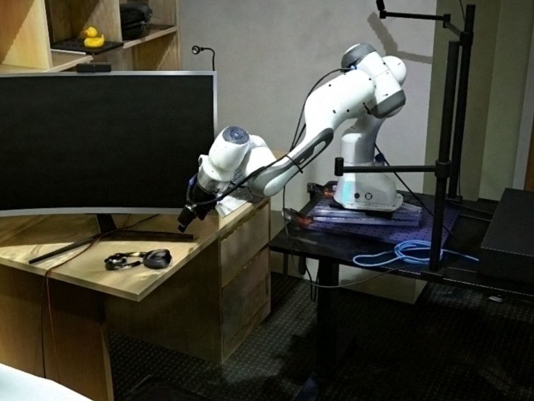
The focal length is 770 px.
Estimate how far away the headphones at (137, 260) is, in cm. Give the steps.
True span ≈ 18.6 cm
Edges: (109, 263), (172, 257)
Span in pixels = √((172 - 109)² + (263 - 257)²) = 63 px
Depth = focal length × true span / span in pixels = 770 × 18.6 / 63 = 227.3 cm
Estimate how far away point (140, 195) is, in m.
2.316
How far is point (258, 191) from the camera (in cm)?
200.8
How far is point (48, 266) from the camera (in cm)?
229.6
